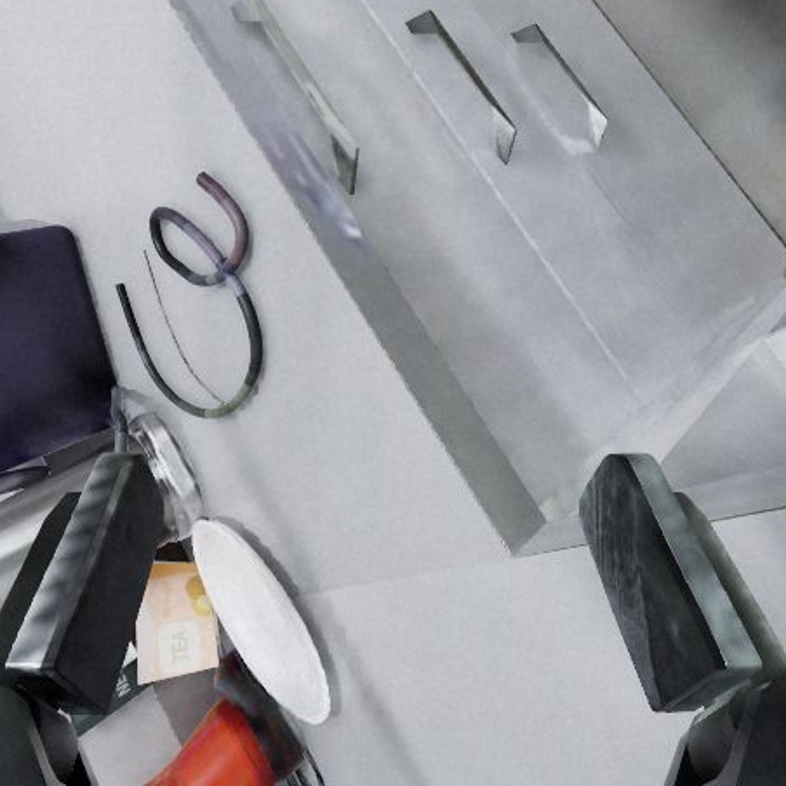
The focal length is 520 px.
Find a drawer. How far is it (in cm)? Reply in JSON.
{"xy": [599, 84], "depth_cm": 68.7}
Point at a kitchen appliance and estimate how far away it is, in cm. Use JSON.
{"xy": [251, 694], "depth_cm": 60.2}
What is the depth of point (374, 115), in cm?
41.6
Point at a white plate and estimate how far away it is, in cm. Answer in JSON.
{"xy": [228, 585], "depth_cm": 62.0}
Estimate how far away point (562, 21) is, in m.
0.726
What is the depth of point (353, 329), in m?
0.291
